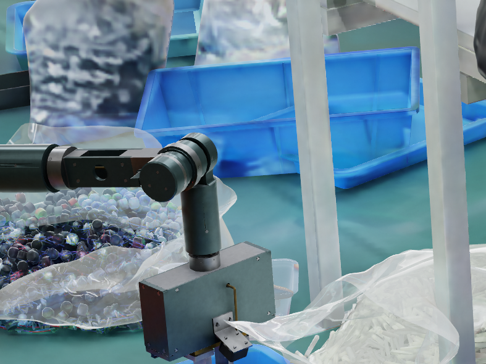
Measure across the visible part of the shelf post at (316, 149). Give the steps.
Physical span ≈ 3.9 cm
Endpoints: (298, 151), (331, 148)
Span in the image = √((331 - 298)² + (151 - 148)²) = 33 px
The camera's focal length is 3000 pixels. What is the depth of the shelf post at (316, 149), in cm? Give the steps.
Depth = focal length · physical span / span in the image = 3000 · 3.9 / 33 = 354.5 cm
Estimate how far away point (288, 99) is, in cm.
417.9
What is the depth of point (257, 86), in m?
4.18
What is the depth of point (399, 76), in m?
4.15
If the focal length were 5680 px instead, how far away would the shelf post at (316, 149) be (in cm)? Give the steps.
Depth = focal length · physical span / span in the image = 5680 · 3.9 / 33 = 671.3 cm
